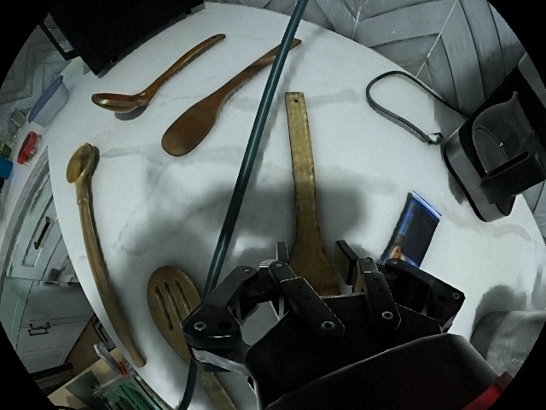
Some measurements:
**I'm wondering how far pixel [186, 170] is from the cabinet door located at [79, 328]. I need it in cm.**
roughly 162.3 cm

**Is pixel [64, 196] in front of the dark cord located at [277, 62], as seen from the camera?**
nope

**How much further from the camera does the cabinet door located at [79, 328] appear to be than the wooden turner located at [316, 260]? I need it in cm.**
roughly 58.8 cm

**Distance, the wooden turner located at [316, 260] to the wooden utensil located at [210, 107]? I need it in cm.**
roughly 22.1 cm

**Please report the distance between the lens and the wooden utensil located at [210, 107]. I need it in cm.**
roughly 23.6 cm

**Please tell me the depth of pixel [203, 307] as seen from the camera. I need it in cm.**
roughly 7.7 cm

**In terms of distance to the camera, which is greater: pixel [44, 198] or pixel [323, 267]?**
pixel [44, 198]

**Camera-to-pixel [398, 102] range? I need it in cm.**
roughly 24.4 cm

